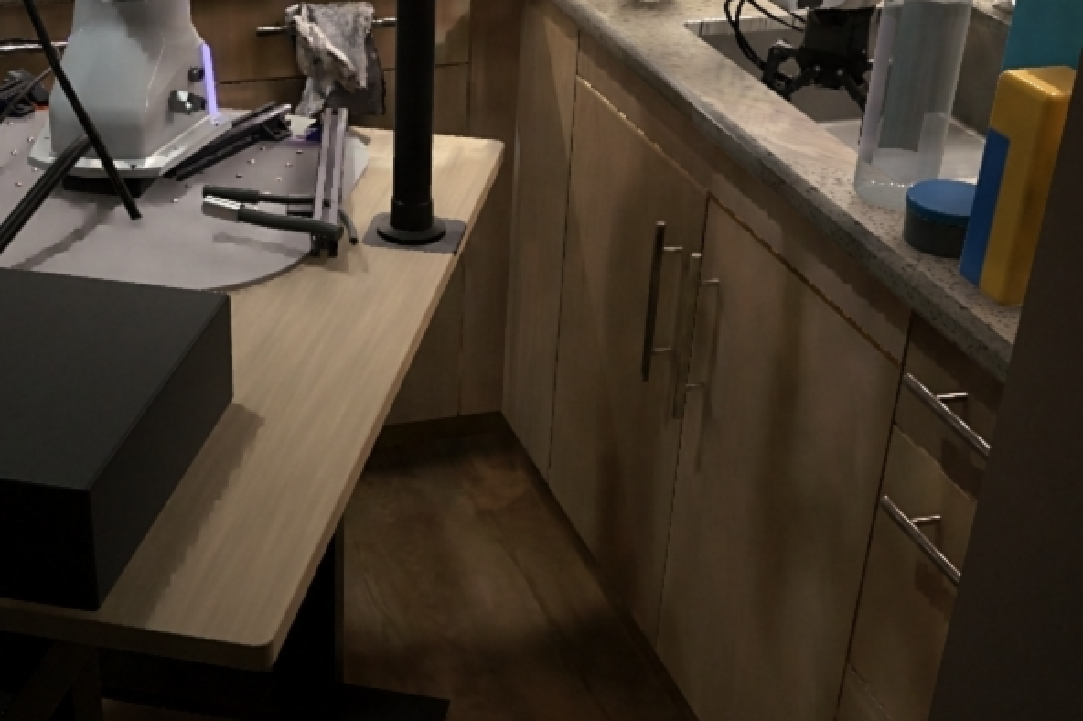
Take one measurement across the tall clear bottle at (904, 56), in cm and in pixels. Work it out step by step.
Real span: about 7.4 cm
Endpoints: (874, 51), (960, 67)
Span in pixels = sqrt((960 - 874)^2 + (67 - 51)^2) = 87 px
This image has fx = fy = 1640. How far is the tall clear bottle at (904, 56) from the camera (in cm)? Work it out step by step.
Distance from the camera = focal length * real span / span in pixels = 1640 * 7.4 / 87 = 139.5 cm
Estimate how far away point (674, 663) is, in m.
2.068
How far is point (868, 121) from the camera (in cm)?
147.7
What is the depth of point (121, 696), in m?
2.083
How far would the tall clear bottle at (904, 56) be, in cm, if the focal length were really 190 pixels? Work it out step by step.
Distance from the camera = focal length * real span / span in pixels = 190 * 7.4 / 87 = 16.2 cm
